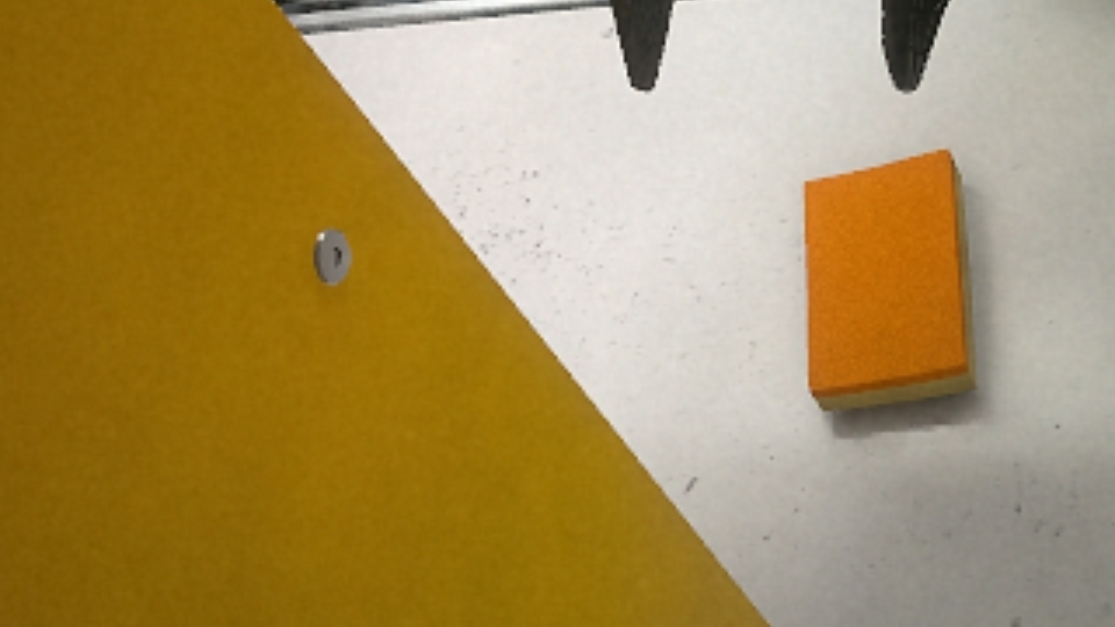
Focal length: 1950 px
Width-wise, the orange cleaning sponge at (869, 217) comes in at 71 mm.
